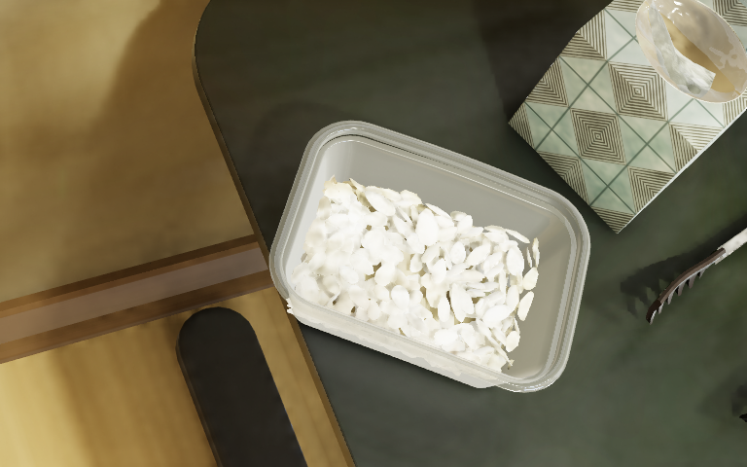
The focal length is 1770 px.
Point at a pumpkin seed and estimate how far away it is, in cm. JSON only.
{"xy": [374, 199], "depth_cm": 113.6}
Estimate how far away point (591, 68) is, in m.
1.130
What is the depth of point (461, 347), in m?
1.121
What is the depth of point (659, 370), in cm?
118.4
